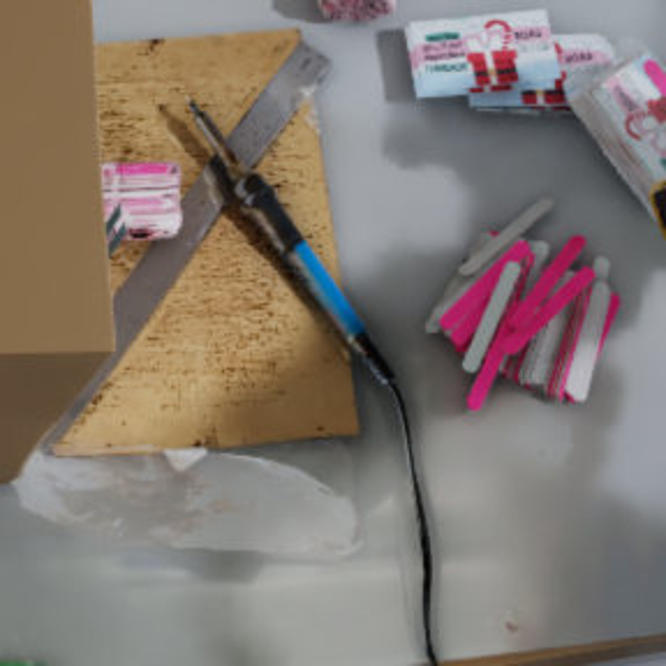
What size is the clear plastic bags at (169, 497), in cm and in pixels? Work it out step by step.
Physical span ≈ 20.3 cm
Endpoints: (18, 497), (355, 497)
Span in pixels = 355 − 18 = 337 px
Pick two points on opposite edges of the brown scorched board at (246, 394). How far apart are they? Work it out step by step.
Physical span ≈ 12.0 cm
Endpoints: (148, 323), (307, 439)
Span in pixels = √((307 − 148)² + (439 − 323)²) = 197 px
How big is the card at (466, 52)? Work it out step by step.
Physical span ≈ 8.9 cm
Endpoints: (416, 57), (552, 44)
Span in pixels = √((552 − 416)² + (57 − 44)²) = 137 px
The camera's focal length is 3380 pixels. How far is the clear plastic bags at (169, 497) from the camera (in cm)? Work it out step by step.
Distance = focal length × physical span ÷ span in pixels = 3380 × 20.3 ÷ 337 = 203.6 cm
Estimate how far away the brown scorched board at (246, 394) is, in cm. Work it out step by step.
Distance = focal length × physical span ÷ span in pixels = 3380 × 12.0 ÷ 197 = 205.9 cm
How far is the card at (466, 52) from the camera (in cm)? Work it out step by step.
Distance = focal length × physical span ÷ span in pixels = 3380 × 8.9 ÷ 137 = 219.6 cm
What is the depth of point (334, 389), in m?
2.053
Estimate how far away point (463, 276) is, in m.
2.086
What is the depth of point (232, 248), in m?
2.086
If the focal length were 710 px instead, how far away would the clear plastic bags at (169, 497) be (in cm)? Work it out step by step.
Distance = focal length × physical span ÷ span in pixels = 710 × 20.3 ÷ 337 = 42.8 cm
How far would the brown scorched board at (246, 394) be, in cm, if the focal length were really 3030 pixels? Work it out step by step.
Distance = focal length × physical span ÷ span in pixels = 3030 × 12.0 ÷ 197 = 184.6 cm
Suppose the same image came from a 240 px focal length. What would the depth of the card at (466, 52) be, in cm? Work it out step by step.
Distance = focal length × physical span ÷ span in pixels = 240 × 8.9 ÷ 137 = 15.6 cm
